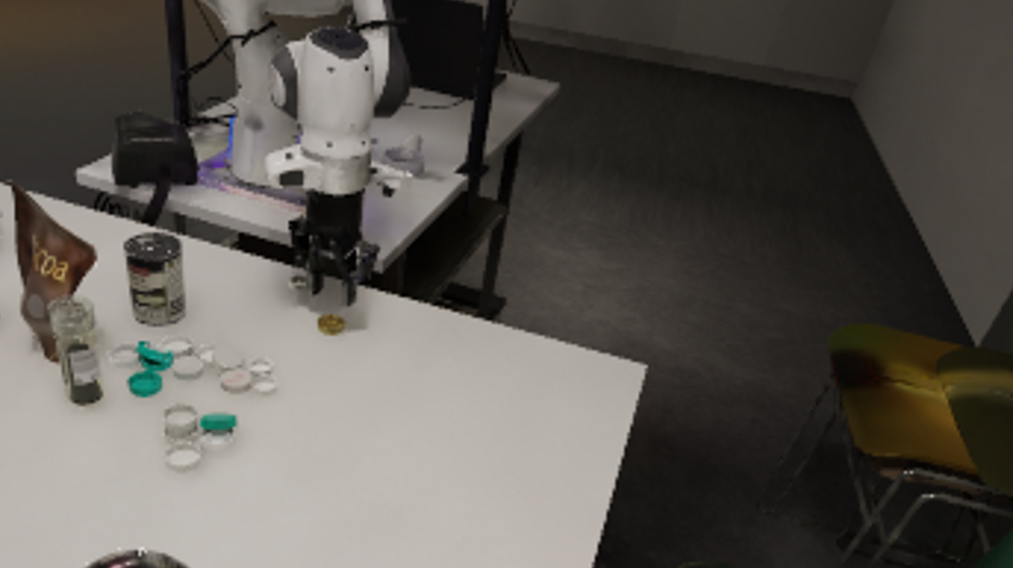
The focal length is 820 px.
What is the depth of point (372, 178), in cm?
107.4
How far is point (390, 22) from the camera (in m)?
1.028
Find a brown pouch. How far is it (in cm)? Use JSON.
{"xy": [63, 272], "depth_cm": 96.9}
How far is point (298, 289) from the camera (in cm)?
125.1
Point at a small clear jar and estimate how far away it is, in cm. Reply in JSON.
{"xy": [83, 389], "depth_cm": 95.8}
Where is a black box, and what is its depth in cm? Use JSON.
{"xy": [175, 157], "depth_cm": 142.0}
